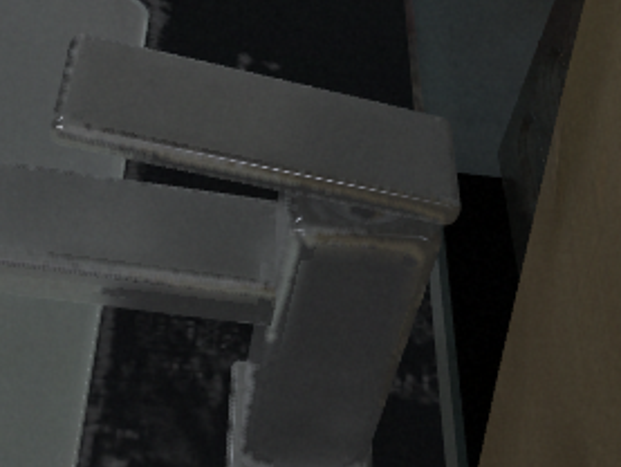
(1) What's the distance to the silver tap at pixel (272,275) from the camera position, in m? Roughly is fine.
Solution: 0.31
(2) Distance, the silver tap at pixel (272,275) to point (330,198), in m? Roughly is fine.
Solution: 0.04
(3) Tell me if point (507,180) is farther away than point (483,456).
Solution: Yes.
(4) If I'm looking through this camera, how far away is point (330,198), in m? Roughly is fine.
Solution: 0.27
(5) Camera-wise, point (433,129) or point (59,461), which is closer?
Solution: point (433,129)
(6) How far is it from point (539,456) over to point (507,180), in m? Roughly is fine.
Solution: 0.99
